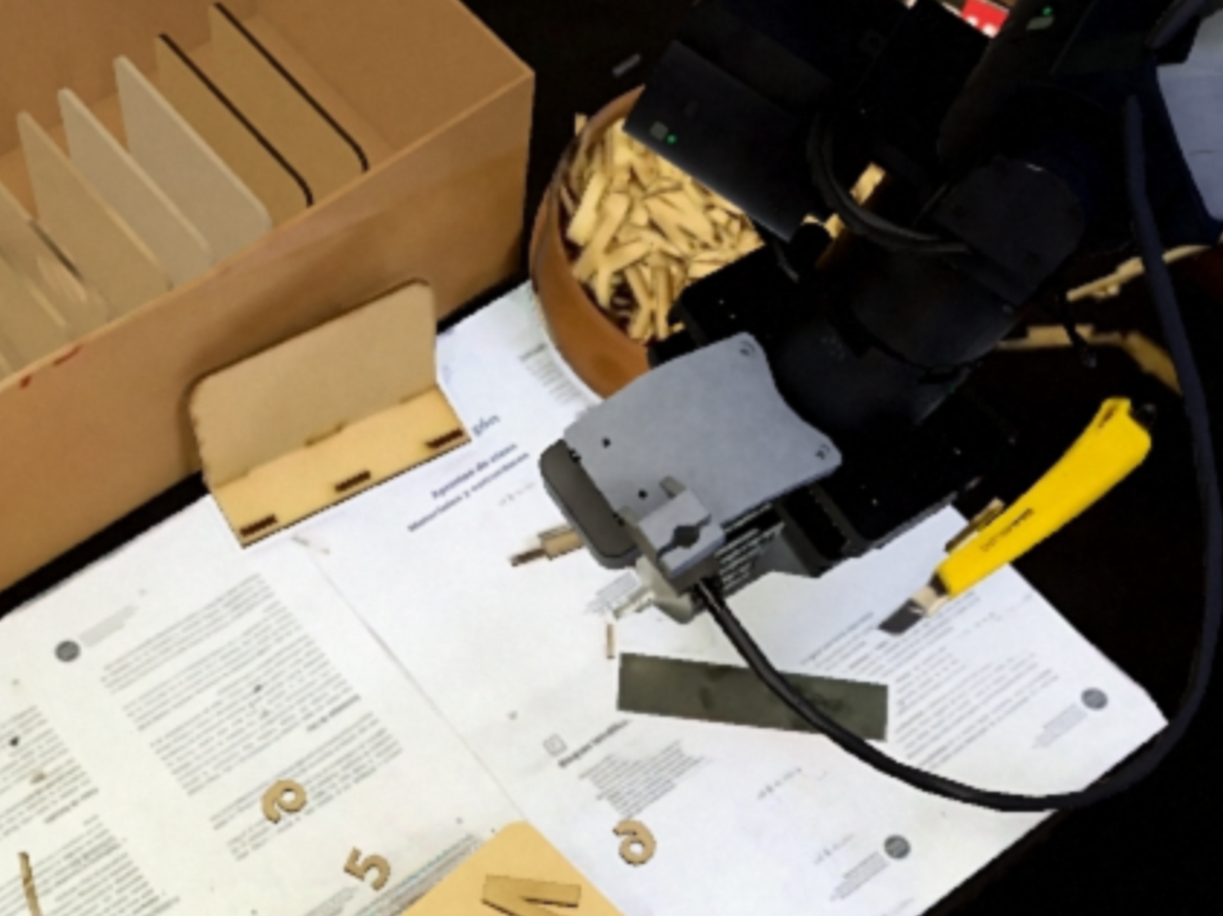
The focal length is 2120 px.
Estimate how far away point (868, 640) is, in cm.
78.6
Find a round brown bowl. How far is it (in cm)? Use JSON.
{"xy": [617, 356], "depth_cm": 79.6}
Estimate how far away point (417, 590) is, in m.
0.793
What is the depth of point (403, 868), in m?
0.744
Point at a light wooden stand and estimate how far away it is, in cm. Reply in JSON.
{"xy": [270, 466], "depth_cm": 81.3}
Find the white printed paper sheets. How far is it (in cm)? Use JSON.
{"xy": [189, 692], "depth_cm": 77.4}
